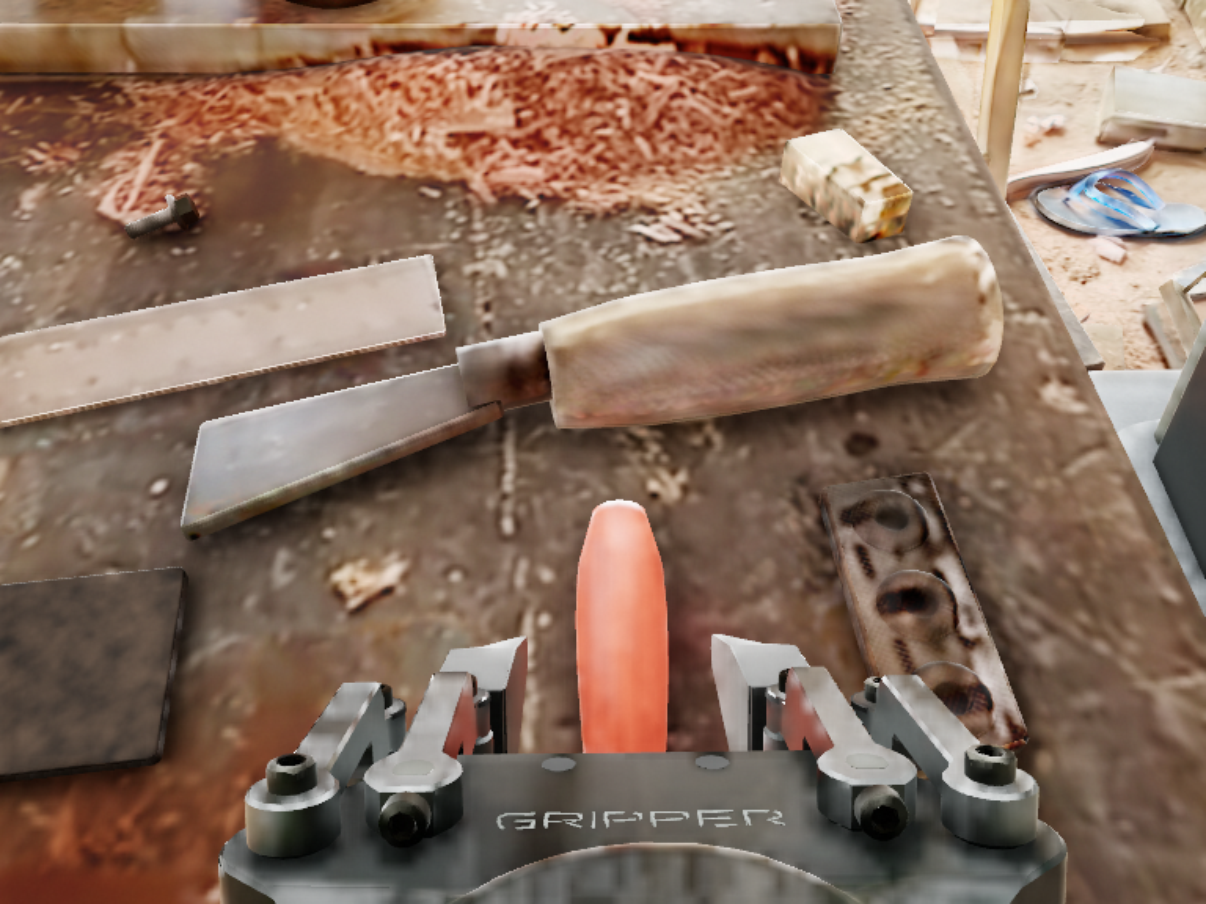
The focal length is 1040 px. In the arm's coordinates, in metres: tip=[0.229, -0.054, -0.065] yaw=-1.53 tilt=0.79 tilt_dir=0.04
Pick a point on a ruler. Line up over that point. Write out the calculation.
Ruler: pixel (258, 339)
Spot straight below the gripper: (618, 649)
Gap right in the image ≈ -0.108 m
Gap up in the image ≈ 0.119 m
Image right, in the arm's axes = (cos(yaw), sin(yaw)) = (cos(-1.53), sin(-1.53)) = (0.041, -0.999)
Image up, in the arm's axes = (-sin(yaw), cos(yaw)) = (0.999, 0.041)
Move = gap right × image right + gap up × image up = -0.108 × (0.041, -0.999) + 0.119 × (0.999, 0.041) = (0.114, 0.113) m
Goal = tip + move = (0.229, -0.054) + (0.114, 0.113) = (0.343, 0.059) m
Distance to move = √(0.114² + 0.113²) = 0.161 m
Lined up before moving (within 0.02 m)? 0.161 ≥ 0.02, so no
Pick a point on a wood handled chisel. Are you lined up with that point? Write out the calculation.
Wood handled chisel: pixel (726, 360)
Spot straight below the gripper: (618, 649)
Gap right in the image ≈ 0.030 m
Gap up in the image ≈ 0.081 m
Image right, in the arm's axes = (cos(yaw), sin(yaw)) = (cos(-1.53), sin(-1.53)) = (0.041, -0.999)
Image up, in the arm's axes = (-sin(yaw), cos(yaw)) = (0.999, 0.041)
Move = gap right × image right + gap up × image up = 0.030 × (0.041, -0.999) + 0.081 × (0.999, 0.041) = (0.082, -0.027) m
Goal = tip + move = (0.229, -0.054) + (0.082, -0.027) = (0.311, -0.081) m
Distance to move = √(0.082² + (-0.027)²) = 0.086 m
Lined up (within 0.02 m)? 0.086 ≥ 0.02, so no
